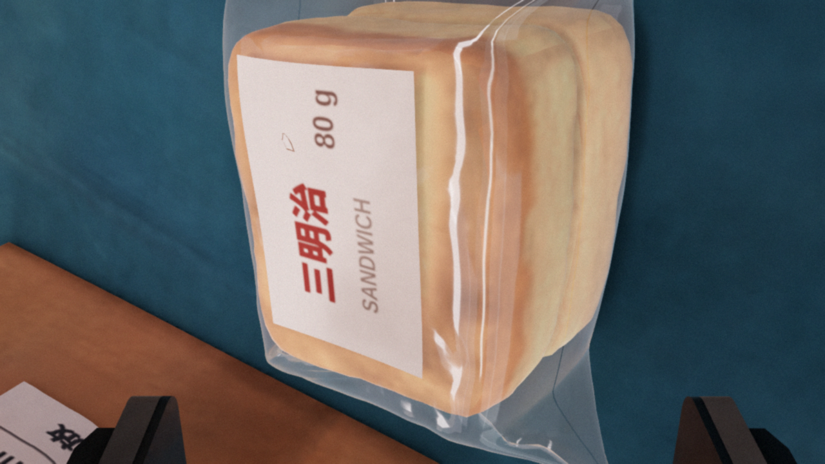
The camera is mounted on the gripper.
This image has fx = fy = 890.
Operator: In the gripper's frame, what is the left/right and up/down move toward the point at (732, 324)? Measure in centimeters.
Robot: right: 7.6 cm and down: 1.8 cm
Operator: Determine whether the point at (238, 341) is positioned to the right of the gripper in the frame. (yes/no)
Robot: no
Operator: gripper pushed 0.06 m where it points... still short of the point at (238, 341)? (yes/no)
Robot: yes
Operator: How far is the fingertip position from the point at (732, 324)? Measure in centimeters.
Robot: around 9.7 cm
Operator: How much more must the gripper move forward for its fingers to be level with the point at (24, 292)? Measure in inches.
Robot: around 5.7 in
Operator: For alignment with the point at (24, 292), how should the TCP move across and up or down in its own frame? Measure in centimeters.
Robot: left: 14.0 cm and down: 5.9 cm
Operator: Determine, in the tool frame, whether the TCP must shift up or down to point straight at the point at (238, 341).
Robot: down
